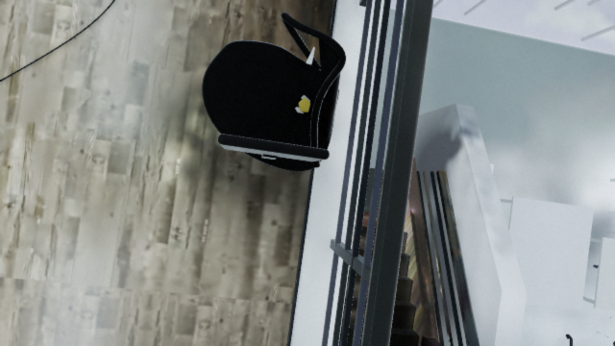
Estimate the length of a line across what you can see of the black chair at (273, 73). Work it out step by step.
True size ≈ 67.2 cm
Edge pixels: (258, 160), (284, 11)
Size in pixels = √((284 - 258)² + (160 - 11)²) = 151 px
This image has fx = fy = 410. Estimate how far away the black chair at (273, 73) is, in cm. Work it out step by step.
Depth = focal length × true size / size in pixels = 410 × 67.2 / 151 = 182.5 cm
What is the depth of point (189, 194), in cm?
230.7
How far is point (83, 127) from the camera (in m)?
2.224
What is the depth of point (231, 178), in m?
2.341
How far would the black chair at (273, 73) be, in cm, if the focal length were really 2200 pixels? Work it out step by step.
Depth = focal length × true size / size in pixels = 2200 × 67.2 / 151 = 979.1 cm
